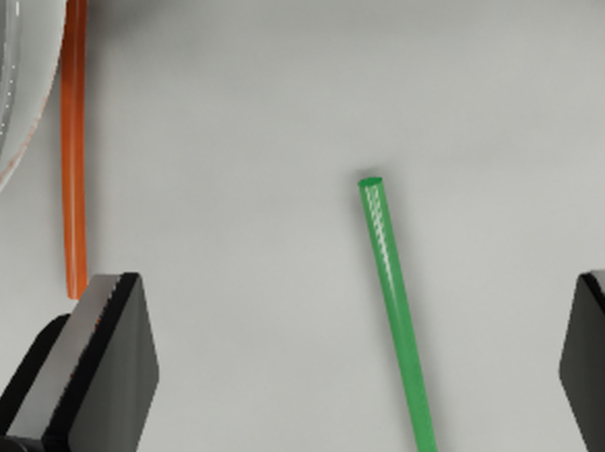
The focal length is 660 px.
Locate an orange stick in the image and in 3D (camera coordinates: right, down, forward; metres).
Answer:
(73, 217), at (-0.075, -0.002, 0.207)

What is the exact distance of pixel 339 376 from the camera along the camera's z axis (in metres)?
0.236

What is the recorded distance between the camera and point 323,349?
0.231 metres

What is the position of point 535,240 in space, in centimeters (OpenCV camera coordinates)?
(7.7, 0.5, 20.9)

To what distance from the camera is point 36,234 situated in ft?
0.720

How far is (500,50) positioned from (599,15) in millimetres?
33

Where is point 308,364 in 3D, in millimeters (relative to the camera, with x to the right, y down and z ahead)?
(2, 50, 235)

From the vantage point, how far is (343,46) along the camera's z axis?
0.186m

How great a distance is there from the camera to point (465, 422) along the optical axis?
0.797 feet

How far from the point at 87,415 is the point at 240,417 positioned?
0.594 feet

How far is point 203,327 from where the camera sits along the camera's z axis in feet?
0.757

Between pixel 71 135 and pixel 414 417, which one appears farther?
pixel 414 417

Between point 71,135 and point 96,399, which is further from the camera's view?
point 71,135

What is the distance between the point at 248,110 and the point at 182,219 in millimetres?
43

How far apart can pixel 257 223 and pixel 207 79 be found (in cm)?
4.9

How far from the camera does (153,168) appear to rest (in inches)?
8.12

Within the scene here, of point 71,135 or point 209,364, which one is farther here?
point 209,364

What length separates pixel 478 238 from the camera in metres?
0.210
